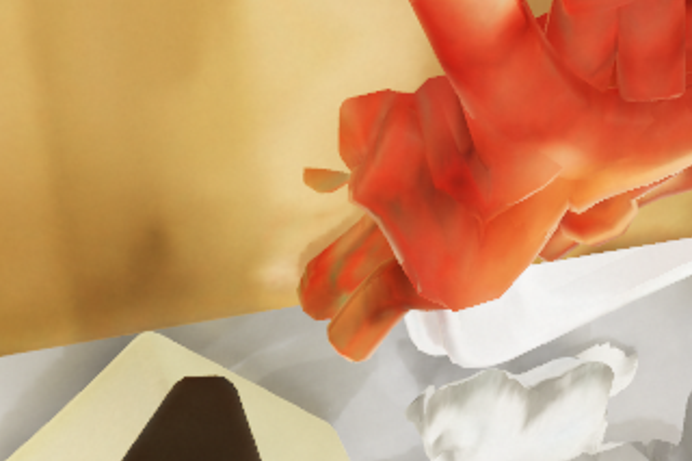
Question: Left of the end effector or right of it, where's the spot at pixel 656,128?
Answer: right

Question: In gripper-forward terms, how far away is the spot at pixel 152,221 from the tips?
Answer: 3 centimeters

